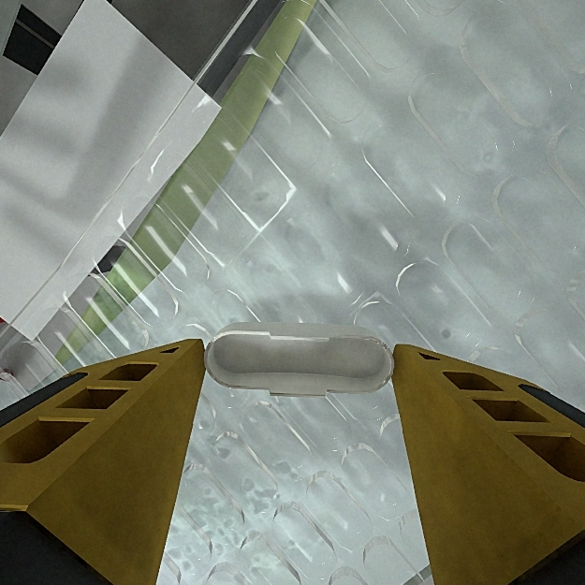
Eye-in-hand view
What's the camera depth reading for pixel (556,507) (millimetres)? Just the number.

35

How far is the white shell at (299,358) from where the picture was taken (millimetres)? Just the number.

101

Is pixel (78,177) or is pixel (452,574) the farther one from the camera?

pixel (78,177)

